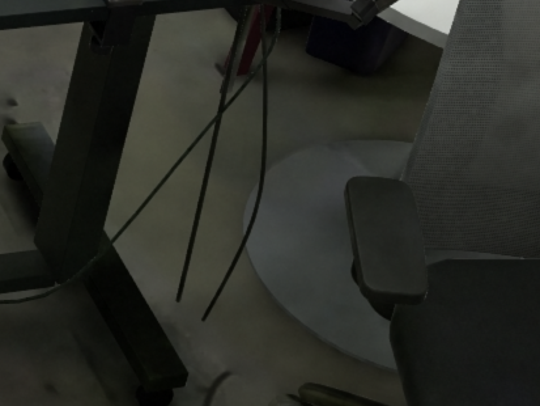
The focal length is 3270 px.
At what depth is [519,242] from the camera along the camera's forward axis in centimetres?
478.4

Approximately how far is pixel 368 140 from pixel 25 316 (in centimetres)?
81.6

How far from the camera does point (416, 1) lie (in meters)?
4.641

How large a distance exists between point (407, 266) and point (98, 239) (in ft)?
2.539

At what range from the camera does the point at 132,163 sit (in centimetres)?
542.9

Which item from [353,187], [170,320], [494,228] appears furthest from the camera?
[170,320]

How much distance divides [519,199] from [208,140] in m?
0.944

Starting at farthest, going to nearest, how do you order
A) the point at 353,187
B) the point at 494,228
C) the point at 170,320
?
the point at 170,320 → the point at 494,228 → the point at 353,187

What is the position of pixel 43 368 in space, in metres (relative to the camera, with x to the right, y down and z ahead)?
(-0.345, 0.252, 4.989)

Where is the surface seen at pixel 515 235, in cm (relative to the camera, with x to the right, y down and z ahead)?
(35.8, 4.7, 477.0)

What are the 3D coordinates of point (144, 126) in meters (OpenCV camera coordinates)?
(-0.211, -0.129, 5.513)

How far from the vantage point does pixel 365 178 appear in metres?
4.486

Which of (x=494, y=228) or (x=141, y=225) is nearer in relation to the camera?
(x=494, y=228)

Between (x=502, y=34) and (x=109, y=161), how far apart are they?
0.705 m

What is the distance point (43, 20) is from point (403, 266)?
1.898ft

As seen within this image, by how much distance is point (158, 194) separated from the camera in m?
5.380

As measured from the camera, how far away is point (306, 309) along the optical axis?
5.220 meters

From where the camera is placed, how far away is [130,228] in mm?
5295

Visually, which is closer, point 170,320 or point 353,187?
point 353,187

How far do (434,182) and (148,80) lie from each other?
1.091m

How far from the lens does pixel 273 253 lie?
530.8 centimetres

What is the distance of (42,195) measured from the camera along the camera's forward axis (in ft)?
16.963

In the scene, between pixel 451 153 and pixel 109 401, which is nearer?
pixel 451 153
